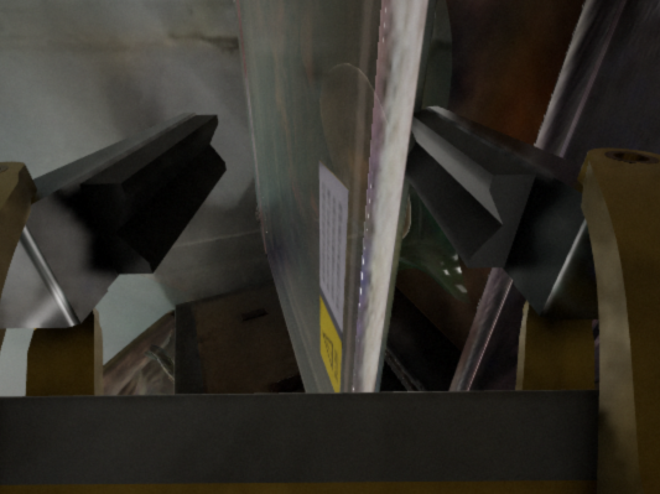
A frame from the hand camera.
what's the forward distance to point [622, 105] from the fingertips along the approach axis
Give it in mm.
6mm
Sideways distance, fingertips to point [622, 105]? Give it in mm.
right: 119mm
Tell me whether point [416, 381] sits left of the fingers. Answer yes or no.
no
how far do I still have to push forward to be even with point [529, 93]
Give it in mm.
91mm
How far should the hand move laterally to line up with point [529, 93]? Give it in mm.
right: 133mm
